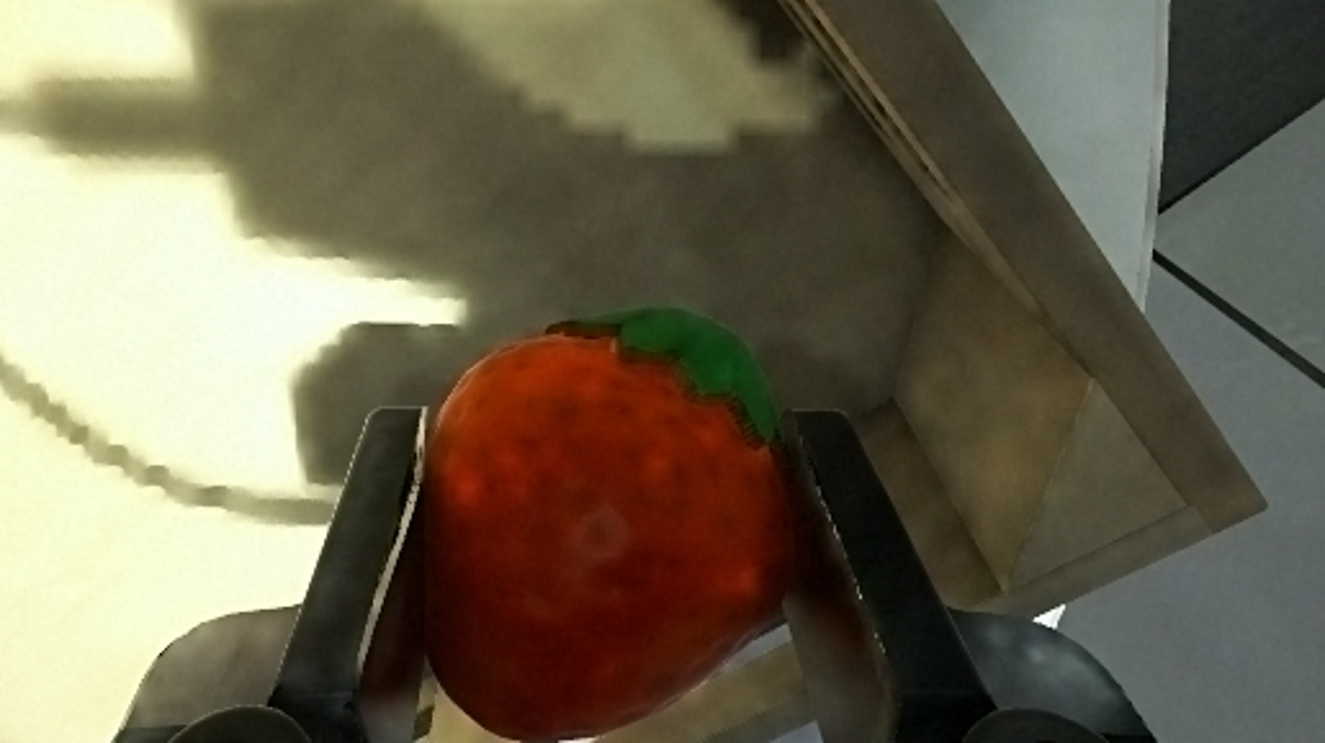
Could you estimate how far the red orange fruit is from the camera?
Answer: It's 7.2 cm away.
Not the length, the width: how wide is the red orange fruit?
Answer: I'd estimate 3.7 cm.
